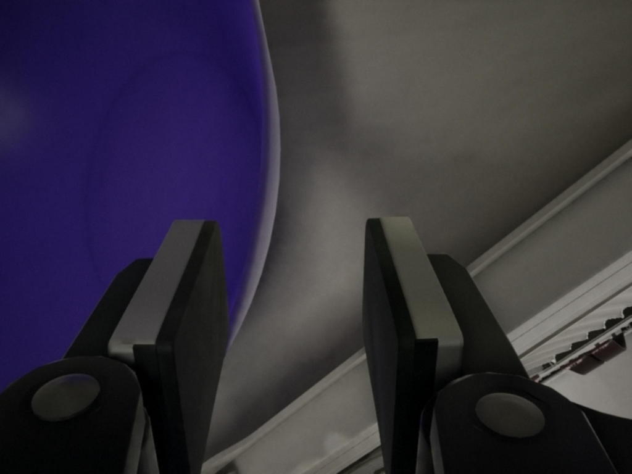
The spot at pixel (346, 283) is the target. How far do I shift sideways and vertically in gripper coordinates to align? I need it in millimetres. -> The gripper should go 12 mm right and 41 mm down.
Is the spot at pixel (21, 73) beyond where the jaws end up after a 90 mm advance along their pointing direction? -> yep
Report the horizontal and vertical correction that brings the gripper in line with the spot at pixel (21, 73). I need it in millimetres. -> Translate 122 mm left and 8 mm up.
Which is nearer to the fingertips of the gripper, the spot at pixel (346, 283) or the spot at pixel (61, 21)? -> Go with the spot at pixel (346, 283).
